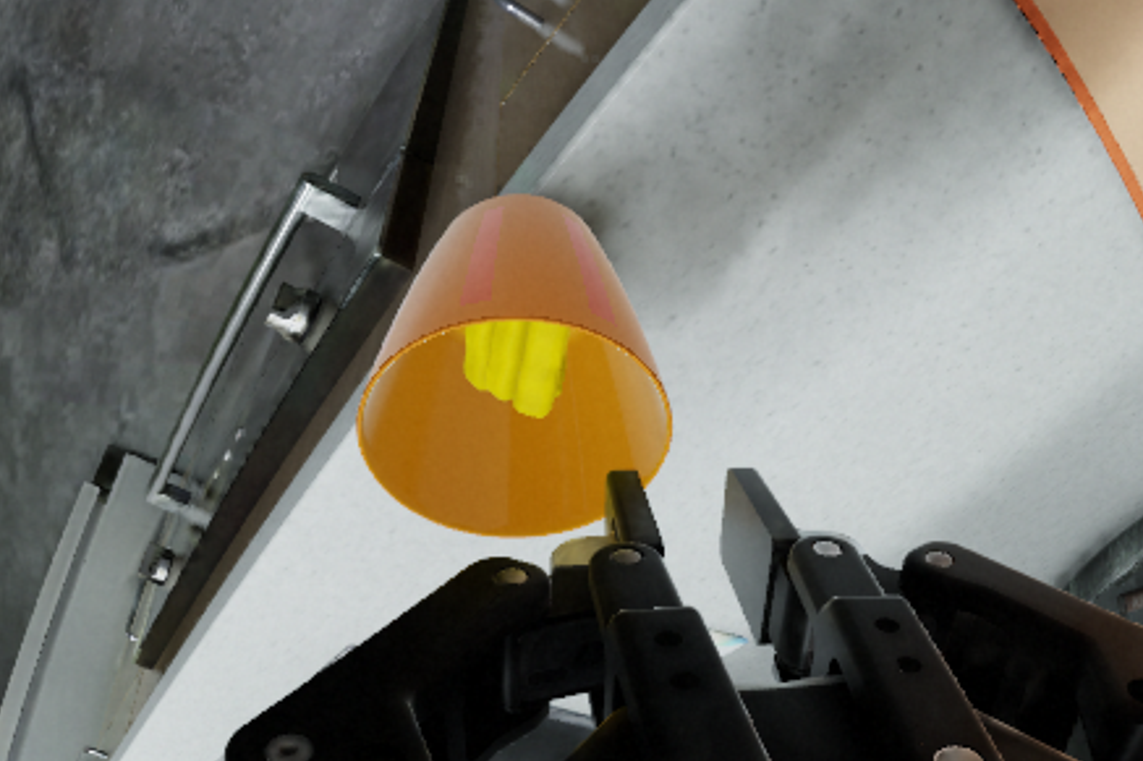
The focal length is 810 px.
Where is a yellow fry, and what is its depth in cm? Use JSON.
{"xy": [500, 377], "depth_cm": 23.8}
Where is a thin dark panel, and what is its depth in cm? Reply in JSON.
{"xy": [435, 53], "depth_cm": 66.3}
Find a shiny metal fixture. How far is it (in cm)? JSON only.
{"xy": [291, 325], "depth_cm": 50.5}
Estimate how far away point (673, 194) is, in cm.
24.2
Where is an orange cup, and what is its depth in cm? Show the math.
Pixel: (474, 485)
Edge pixels: (458, 530), (600, 246)
Apparent span = √((600 − 458)² + (530 − 246)²) = 318 px
True span ≈ 8.8 cm
Distance = focal length × true span ÷ apparent span = 810 × 8.8 ÷ 318 = 22.4 cm
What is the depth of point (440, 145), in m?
0.535
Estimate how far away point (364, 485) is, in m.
0.330
